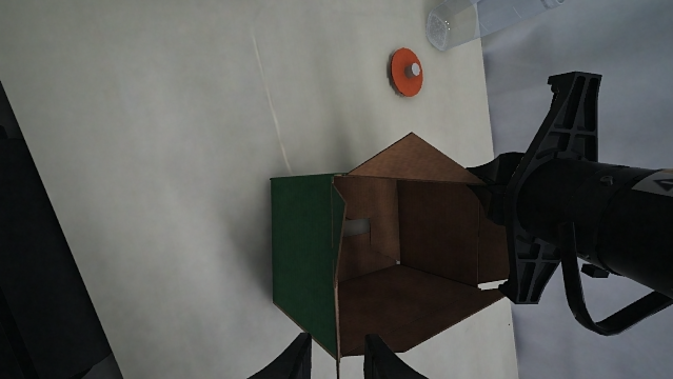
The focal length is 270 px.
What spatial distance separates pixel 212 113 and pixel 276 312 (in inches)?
9.07

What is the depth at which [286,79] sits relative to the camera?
0.321 m

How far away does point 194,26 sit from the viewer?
26.4cm

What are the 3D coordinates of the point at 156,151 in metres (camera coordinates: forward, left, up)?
(0.249, 0.163, 0.035)

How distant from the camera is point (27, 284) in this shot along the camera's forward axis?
0.594 m

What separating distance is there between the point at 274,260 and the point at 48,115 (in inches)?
8.79

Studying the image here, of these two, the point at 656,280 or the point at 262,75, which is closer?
the point at 656,280

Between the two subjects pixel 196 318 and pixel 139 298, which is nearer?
pixel 139 298

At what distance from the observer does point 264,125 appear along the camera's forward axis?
307 millimetres

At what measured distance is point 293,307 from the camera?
26.8cm

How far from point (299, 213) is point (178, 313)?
0.499 feet

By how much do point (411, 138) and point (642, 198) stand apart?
0.367ft

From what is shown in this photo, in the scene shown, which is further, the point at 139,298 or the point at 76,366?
the point at 76,366

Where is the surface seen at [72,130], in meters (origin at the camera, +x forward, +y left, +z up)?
(0.217, 0.209, 0.047)

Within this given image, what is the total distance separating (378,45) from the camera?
40.2cm

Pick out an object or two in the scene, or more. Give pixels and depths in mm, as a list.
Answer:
- cap (408, 63): 424 mm
- box (464, 246): 339 mm

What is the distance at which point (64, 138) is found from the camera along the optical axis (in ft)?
0.705

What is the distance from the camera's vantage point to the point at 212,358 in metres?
0.281
